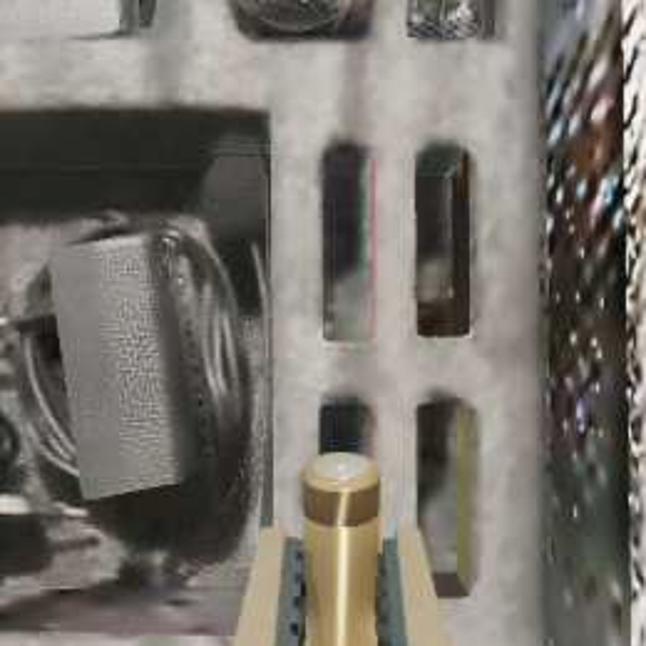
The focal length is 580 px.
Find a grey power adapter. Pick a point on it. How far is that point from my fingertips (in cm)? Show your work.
Where the fingertips would meet: pixel (340, 582), depth: about 10.1 cm
Grey power adapter: pixel (127, 326), depth: about 16.0 cm
Ahead = object depth - fingertip depth = 16.0 - 10.1 = 5.9 cm
Right of the fingertips: about -5.8 cm
Down from the fingertips: about -4.7 cm
Straight-line distance = sqrt(ahead^2 + right^2 + down^2) = sqrt(5.9^2 + (-5.8)^2 + (-4.7)^2) = 9.5 cm
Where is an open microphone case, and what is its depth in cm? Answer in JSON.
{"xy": [617, 83], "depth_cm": 12.4}
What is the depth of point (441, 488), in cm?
18.2
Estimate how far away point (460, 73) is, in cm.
16.5
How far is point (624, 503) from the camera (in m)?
0.12
